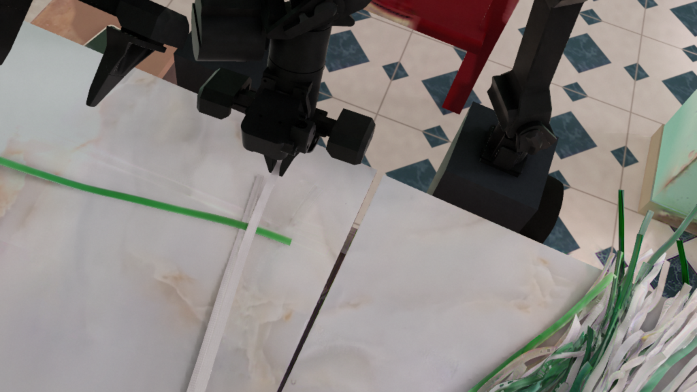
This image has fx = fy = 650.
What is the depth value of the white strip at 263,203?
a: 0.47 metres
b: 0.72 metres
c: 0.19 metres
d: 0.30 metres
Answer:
b
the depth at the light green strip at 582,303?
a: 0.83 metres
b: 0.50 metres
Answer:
a
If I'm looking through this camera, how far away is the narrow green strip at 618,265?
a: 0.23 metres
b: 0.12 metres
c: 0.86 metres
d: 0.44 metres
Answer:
c
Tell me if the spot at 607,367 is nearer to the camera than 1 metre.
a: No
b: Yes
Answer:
b
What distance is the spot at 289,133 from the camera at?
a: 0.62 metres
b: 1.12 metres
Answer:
a
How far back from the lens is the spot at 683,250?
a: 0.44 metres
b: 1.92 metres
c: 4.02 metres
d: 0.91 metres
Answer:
d
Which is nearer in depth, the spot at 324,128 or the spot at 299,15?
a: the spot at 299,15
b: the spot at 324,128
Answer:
a
